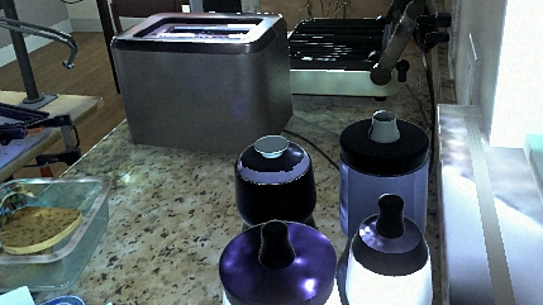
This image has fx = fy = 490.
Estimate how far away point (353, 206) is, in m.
0.383
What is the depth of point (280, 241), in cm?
29.0
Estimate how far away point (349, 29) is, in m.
1.117
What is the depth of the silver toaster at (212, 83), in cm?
82.6
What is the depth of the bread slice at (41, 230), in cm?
62.1
